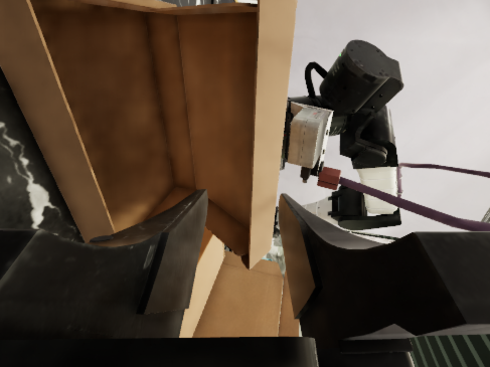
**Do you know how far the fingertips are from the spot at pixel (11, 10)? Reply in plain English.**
It's 13.6 cm.

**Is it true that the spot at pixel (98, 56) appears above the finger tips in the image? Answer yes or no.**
Yes.

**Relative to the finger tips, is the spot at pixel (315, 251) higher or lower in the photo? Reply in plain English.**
In the photo, the spot at pixel (315, 251) appears lower than the finger tips.

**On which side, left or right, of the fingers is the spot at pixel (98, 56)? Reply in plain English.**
I'm going with left.

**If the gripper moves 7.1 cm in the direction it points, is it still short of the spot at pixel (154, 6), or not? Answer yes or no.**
yes

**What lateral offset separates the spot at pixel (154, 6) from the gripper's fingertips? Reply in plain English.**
Roughly 6.7 cm left.

